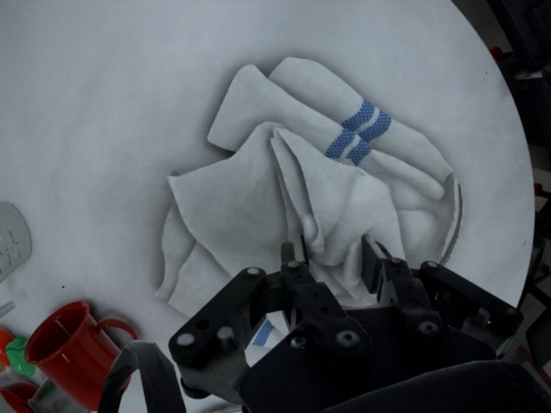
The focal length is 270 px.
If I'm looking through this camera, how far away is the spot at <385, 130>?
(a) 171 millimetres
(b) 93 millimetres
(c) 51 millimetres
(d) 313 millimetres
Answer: (a) 171 millimetres
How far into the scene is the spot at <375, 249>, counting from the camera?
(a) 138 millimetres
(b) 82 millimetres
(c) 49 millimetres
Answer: (a) 138 millimetres
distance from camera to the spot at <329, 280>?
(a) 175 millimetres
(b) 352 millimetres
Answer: (a) 175 millimetres
